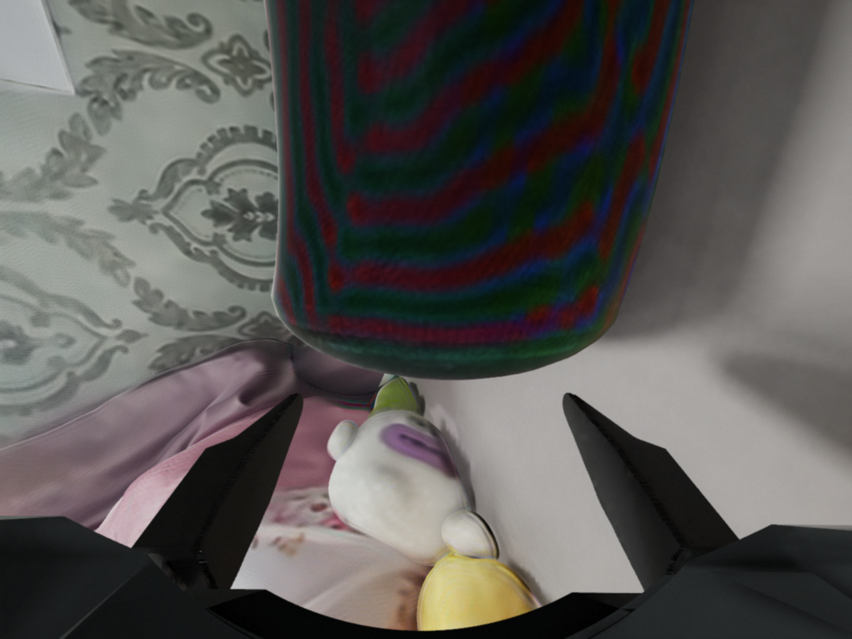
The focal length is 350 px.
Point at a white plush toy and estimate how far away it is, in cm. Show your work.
Position in the image: (411, 502)
Edge pixels: (342, 521), (456, 464)
Span in pixels = sqrt((456 - 342)**2 + (521 - 464)**2) = 127 px
Actual span ~ 11.5 cm
Depth = focal length * actual span / span in pixels = 350 * 11.5 / 127 = 31.7 cm
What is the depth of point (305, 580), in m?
0.28
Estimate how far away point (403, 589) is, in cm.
29.6
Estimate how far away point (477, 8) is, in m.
0.08
